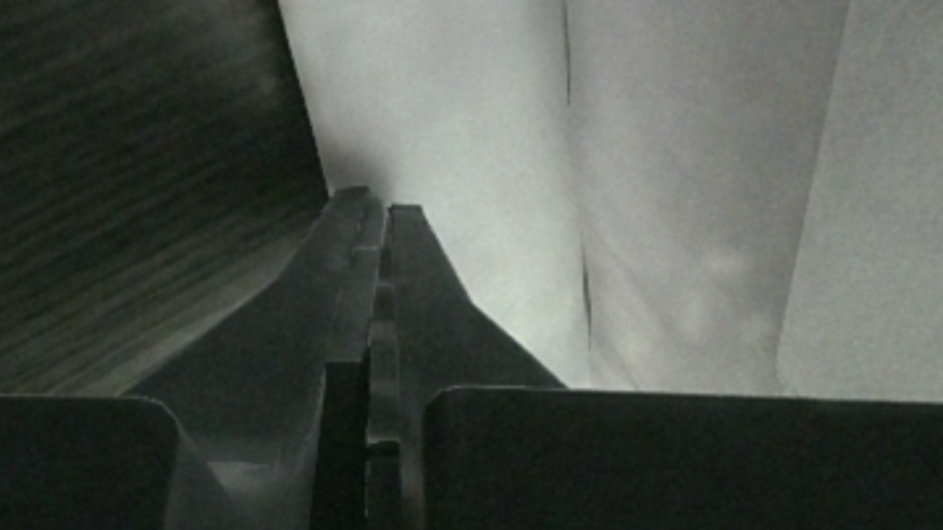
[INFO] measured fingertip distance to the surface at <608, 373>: 0.10 meters
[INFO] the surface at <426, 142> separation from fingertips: 0.01 meters
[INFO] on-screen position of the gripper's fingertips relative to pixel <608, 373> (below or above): above
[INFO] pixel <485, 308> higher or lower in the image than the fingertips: lower
